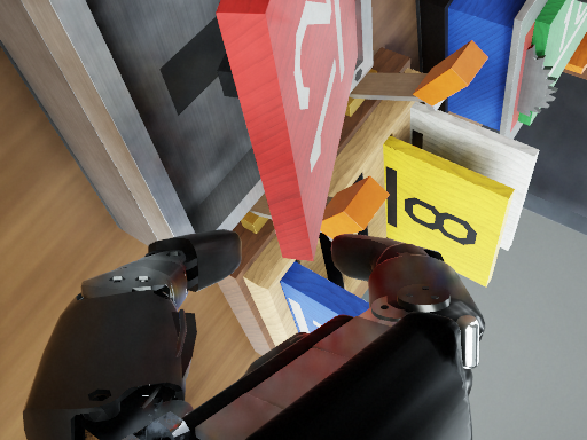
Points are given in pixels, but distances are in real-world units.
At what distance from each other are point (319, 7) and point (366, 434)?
0.135 meters

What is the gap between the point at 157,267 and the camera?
185 mm

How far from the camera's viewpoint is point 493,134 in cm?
37.4

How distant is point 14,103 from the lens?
200mm

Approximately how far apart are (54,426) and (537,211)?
118.9 centimetres

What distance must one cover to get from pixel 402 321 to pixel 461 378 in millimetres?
18

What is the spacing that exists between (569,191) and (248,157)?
40.76 inches

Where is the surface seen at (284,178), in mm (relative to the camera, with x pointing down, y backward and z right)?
(-13, -193, -3)

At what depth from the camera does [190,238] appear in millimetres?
201

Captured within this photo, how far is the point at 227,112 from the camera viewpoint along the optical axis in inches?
9.67

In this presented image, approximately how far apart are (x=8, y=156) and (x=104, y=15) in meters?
0.063

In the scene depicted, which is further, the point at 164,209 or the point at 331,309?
the point at 331,309

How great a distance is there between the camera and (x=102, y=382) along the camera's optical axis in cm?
12.6

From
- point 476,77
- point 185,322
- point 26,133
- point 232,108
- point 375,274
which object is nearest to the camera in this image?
point 185,322

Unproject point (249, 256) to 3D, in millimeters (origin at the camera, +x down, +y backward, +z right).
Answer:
(20, -338, -24)

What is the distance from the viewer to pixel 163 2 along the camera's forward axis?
0.631 feet

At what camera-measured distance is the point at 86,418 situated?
0.121 meters

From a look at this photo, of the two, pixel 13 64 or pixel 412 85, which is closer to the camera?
pixel 13 64

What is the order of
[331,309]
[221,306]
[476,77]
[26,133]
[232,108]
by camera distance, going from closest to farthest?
[26,133] → [232,108] → [331,309] → [221,306] → [476,77]

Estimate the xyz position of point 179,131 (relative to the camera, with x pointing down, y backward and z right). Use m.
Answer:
(-0.032, -0.226, -0.041)

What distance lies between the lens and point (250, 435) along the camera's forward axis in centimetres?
10.9

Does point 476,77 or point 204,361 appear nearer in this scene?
point 204,361

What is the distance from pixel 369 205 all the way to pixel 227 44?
0.138 meters
